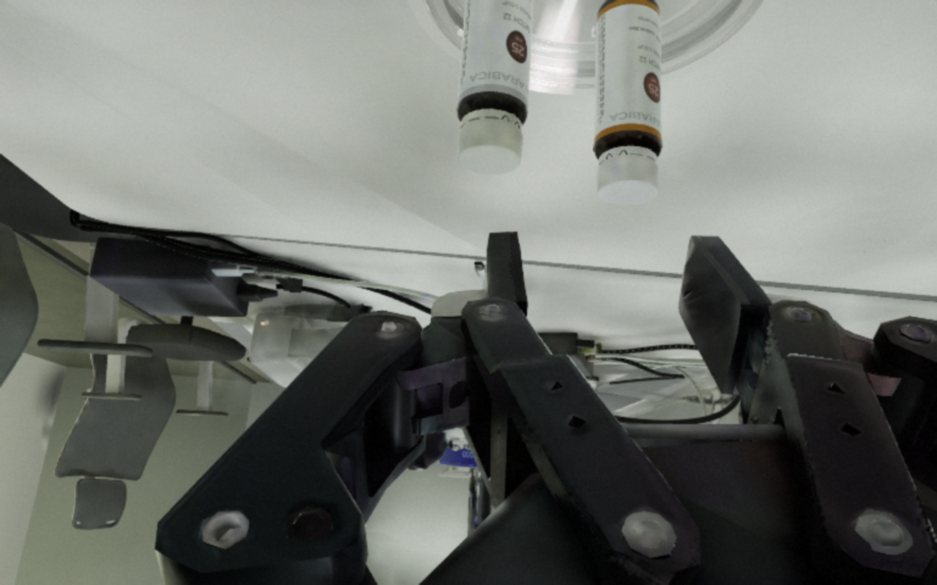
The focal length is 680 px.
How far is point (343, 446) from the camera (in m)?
0.099
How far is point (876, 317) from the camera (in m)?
0.654
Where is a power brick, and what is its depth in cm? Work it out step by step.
Pixel: (173, 289)
Edges: (91, 262), (248, 303)
Apparent size = √((248 - 91)² + (303 - 262)²) = 162 px
Real size ≈ 15.0 cm
Distance from the camera = focal length · real size / apparent size = 680 · 15.0 / 162 = 63.0 cm
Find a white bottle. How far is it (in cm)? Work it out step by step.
Pixel: (505, 74)
Edges: (461, 59), (530, 62)
Apparent size = √((530 - 461)² + (62 - 59)²) = 69 px
Real size ≈ 2.3 cm
Distance from the camera = focal length · real size / apparent size = 680 · 2.3 / 69 = 22.7 cm
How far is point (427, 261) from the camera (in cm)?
58.5
